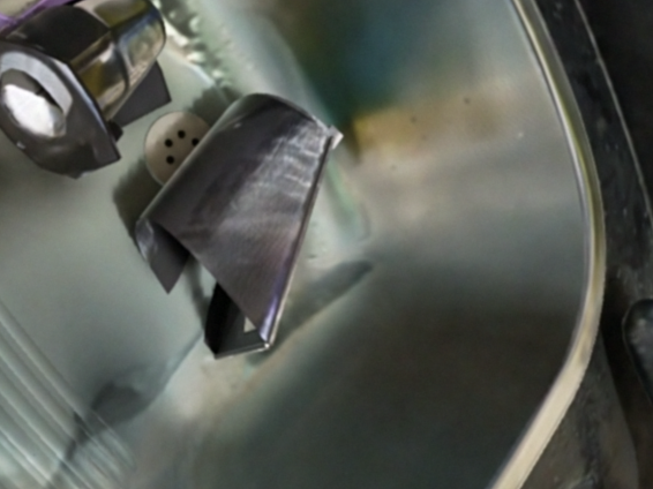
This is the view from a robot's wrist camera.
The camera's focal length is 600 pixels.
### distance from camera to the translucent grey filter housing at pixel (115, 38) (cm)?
About 28.7 centimetres.

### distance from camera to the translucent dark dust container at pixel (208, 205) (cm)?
About 30.2 centimetres.

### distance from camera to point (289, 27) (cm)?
About 39.8 centimetres.

